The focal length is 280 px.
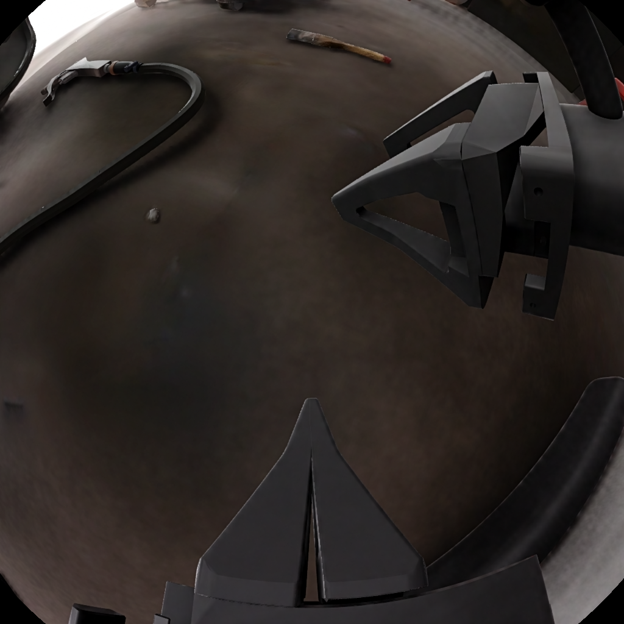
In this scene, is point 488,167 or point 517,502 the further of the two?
point 517,502

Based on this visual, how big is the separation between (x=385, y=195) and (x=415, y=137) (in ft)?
0.24

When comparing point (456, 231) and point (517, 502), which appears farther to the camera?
point (517, 502)

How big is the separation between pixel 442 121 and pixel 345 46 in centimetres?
35.7

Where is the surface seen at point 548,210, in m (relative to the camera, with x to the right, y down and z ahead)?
(0.057, -0.025, 0.048)

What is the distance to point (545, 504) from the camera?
0.395 ft

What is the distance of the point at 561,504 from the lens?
0.11 m

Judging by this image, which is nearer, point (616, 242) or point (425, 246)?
point (616, 242)

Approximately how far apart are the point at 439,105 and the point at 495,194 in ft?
0.30

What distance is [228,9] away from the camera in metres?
0.29

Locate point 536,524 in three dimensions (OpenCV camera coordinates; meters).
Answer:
(0.156, 0.148, 0.111)

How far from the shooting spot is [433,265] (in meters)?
0.10

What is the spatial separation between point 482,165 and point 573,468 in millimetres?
243

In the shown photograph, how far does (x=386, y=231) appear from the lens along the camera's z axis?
11.6 centimetres

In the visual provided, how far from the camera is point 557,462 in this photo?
5.83 inches

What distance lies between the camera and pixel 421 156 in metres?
0.06

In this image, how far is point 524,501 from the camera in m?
0.14
